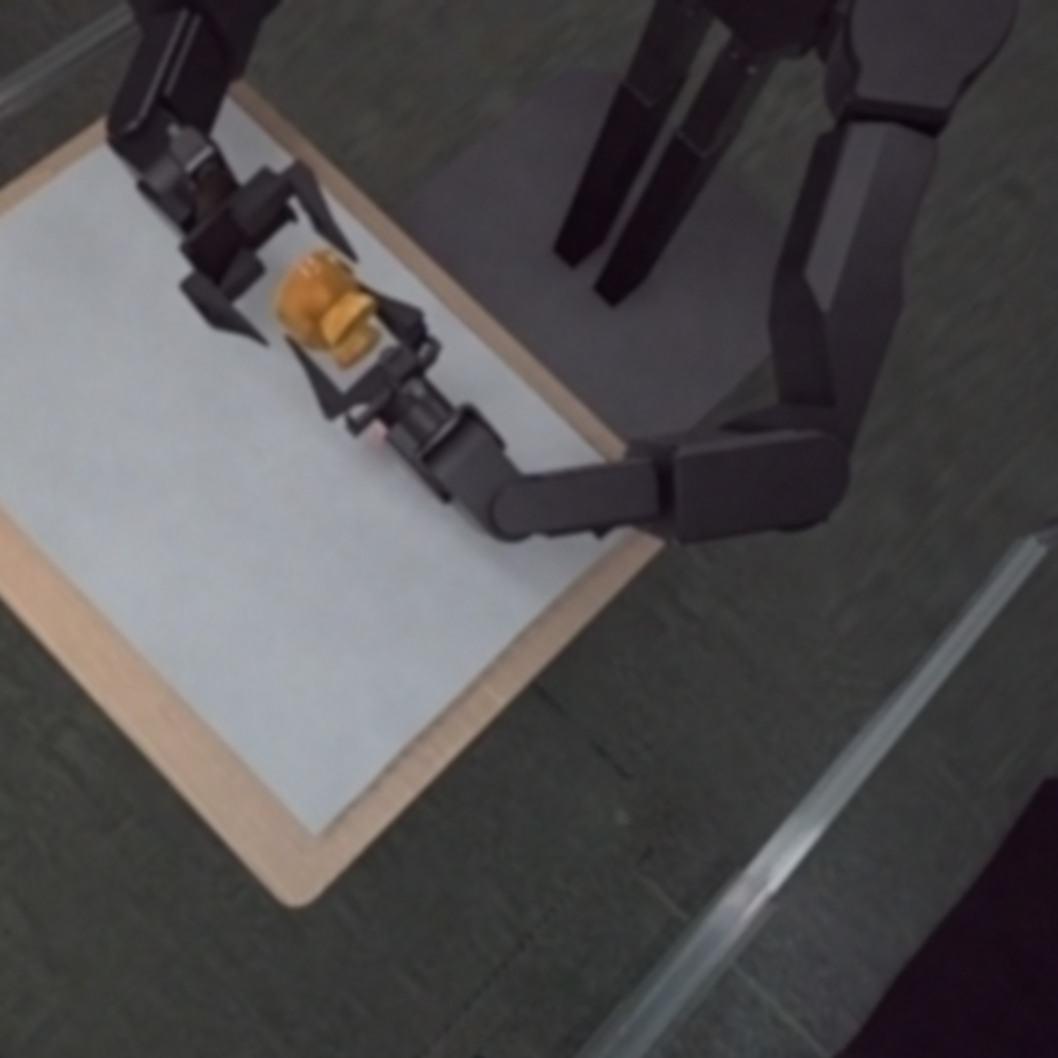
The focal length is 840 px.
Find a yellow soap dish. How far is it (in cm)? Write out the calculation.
Position in the image: (305, 307)
Endpoints: (298, 343), (357, 284)
Span in the image = √((357 − 298)² + (343 − 284)²) = 83 px
Real span ≈ 6.8 cm
Depth = focal length × real span ÷ span in the image = 840 × 6.8 ÷ 83 = 68.8 cm
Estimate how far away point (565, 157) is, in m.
1.422
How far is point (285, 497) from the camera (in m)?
0.874
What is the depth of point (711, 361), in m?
1.366
